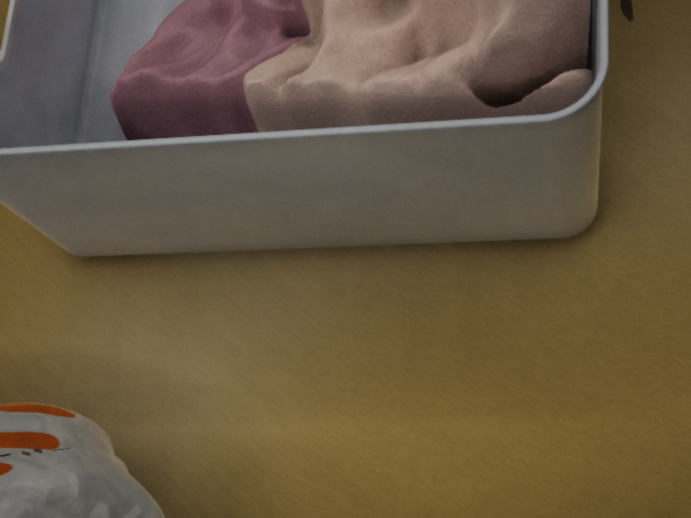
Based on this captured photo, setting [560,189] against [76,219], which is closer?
[560,189]

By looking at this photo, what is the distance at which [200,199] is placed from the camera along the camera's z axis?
0.784 metres

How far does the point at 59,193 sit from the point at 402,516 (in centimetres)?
27.2

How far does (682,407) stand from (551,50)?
8.34 inches

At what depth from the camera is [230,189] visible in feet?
2.520

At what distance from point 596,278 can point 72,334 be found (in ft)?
1.096

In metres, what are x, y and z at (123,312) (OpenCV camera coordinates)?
(-0.142, 0.034, 0.868)

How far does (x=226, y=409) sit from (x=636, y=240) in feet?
0.874

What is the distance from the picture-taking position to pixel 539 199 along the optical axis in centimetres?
75.5

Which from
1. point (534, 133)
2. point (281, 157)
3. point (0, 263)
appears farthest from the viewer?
point (0, 263)

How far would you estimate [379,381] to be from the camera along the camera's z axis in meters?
0.805

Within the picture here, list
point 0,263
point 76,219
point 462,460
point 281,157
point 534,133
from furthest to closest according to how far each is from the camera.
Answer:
point 0,263, point 76,219, point 462,460, point 281,157, point 534,133

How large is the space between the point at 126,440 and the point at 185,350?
6.6cm

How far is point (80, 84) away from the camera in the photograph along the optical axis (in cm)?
93.4

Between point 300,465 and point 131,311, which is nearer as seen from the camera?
point 300,465

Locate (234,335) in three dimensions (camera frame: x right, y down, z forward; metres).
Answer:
(-0.069, 0.047, 0.842)

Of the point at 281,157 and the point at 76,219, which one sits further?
the point at 76,219

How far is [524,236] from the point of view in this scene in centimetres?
80.8

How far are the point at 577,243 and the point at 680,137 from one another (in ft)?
0.299

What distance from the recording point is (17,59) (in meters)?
0.865

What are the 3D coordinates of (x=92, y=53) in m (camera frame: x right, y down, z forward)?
(-0.178, -0.144, 0.950)

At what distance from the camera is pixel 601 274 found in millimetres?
796

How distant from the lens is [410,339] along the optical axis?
0.811 meters
